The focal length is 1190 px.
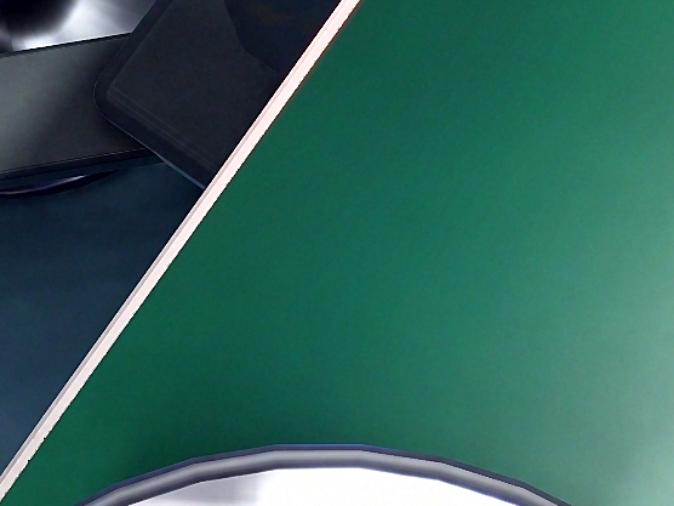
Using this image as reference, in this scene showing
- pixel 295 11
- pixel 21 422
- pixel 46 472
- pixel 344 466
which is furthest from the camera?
pixel 21 422

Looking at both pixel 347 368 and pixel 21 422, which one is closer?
pixel 347 368

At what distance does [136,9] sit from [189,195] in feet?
0.51

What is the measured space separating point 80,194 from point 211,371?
83.1 centimetres

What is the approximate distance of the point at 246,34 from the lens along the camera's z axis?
0.69 metres

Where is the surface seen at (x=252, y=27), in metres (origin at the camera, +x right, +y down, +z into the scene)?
(-0.047, -0.125, 0.660)

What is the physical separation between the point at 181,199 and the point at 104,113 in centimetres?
16.2

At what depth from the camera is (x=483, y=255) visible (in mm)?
161

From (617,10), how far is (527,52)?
0.01m

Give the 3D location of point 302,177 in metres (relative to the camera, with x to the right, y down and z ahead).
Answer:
(-0.005, -0.010, 0.163)

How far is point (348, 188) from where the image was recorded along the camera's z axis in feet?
0.53

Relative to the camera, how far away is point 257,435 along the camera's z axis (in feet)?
0.52

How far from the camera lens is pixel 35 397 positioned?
0.95m

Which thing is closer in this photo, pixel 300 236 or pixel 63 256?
pixel 300 236

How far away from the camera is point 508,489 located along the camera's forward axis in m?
0.09

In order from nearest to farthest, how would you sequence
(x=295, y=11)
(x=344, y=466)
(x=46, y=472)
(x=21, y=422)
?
(x=344, y=466) < (x=46, y=472) < (x=295, y=11) < (x=21, y=422)

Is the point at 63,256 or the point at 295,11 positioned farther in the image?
the point at 63,256

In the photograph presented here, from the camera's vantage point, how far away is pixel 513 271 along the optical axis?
16.0 centimetres

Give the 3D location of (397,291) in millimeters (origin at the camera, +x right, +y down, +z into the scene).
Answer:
(8, 5, 161)

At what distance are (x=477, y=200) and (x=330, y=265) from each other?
0.072 ft

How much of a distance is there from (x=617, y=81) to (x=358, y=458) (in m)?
0.09

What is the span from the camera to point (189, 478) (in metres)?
0.09

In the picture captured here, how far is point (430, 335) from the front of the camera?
160mm
